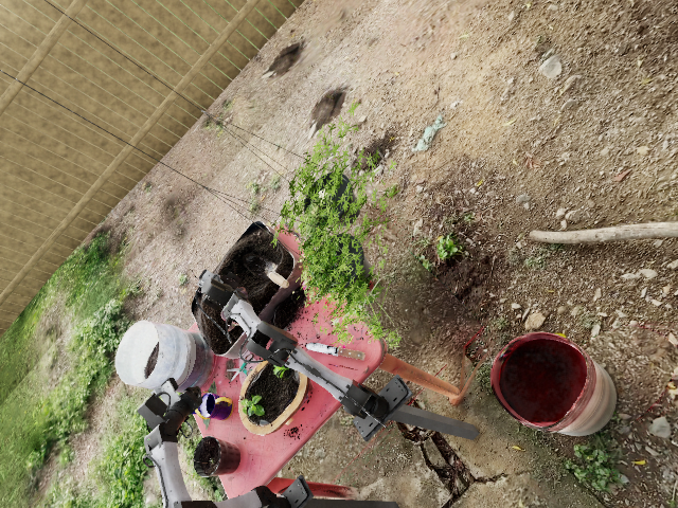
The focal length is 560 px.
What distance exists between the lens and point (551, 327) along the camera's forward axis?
2.206 m

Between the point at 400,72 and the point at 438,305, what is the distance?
146.4cm

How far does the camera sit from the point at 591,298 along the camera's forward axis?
7.059ft

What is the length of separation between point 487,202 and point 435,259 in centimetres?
35.2

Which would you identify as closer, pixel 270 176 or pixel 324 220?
pixel 324 220

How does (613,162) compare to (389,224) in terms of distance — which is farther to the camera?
(389,224)

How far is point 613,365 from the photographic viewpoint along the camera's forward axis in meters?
2.018

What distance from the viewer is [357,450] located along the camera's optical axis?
2.515m

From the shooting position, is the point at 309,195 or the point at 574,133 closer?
the point at 309,195

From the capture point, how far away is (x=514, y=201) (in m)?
2.492

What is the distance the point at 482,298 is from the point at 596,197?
2.036ft

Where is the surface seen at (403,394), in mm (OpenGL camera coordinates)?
(191, -419, -1678)

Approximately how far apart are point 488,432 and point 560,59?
1737mm

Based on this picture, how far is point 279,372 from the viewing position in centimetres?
185.4

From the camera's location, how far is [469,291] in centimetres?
248.3

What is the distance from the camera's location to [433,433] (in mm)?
2342

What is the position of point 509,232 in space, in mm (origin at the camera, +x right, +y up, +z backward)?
(743, 95, -2458)
